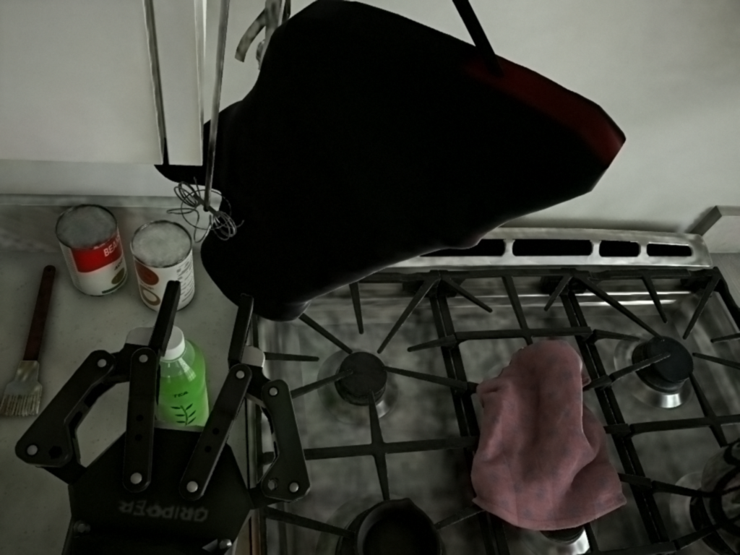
Check: the hanging whisk located at (209, 174) nearer than 80 centimetres to camera? True or false?
true
Please compute the straight-line distance between the black oven mitt located at (402, 157) and the red label can located at (79, 230). In cm, please. A rough figure will do. Reply in plain English.
I get 60 centimetres.
Relative to the camera, is the red label can located at (79, 230) farther off than the black oven mitt located at (402, 157)? True or false?
true
Is the surface at (566, 277) nearer to the camera than the surface at (48, 509), or the other way round? Reply in plain English.
The surface at (48, 509), it seems.
Of the surface at (588, 61) and the surface at (608, 186), which lies nearer to the camera? Reply in plain English.
Looks like the surface at (588, 61).
how far apart the hanging whisk located at (209, 174) and the pink towel located at (529, 465)
In cm, please. A rough figure will do. Reply in plain English.
About 57 centimetres.
Which one's further back, the surface at (238, 56) or the pink towel located at (529, 465)? Reply in plain English.
The pink towel located at (529, 465).
